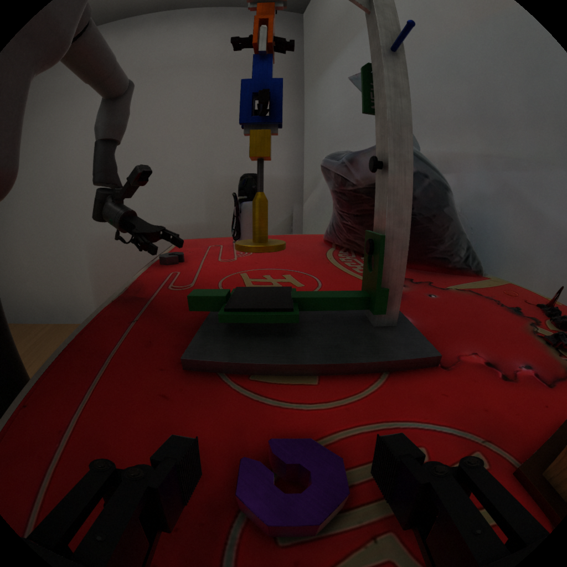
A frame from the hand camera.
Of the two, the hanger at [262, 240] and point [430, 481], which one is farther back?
The hanger at [262, 240]

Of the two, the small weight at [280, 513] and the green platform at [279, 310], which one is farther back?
The green platform

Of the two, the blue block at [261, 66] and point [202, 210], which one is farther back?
Point [202, 210]

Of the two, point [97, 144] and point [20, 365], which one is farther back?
Point [97, 144]

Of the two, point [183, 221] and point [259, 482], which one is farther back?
Point [183, 221]

